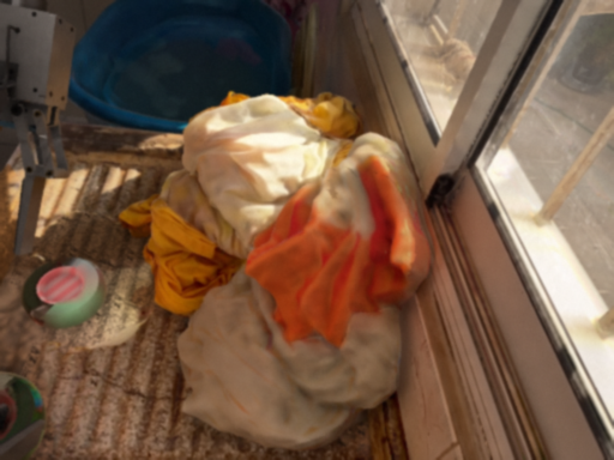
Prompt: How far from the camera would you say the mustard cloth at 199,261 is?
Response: approx. 545 millimetres

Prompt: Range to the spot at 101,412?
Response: approx. 489 millimetres

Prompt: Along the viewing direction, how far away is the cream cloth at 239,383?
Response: approx. 456 millimetres

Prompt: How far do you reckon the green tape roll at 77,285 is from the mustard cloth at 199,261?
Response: approx. 153 millimetres

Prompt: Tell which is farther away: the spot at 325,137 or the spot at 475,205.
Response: the spot at 325,137

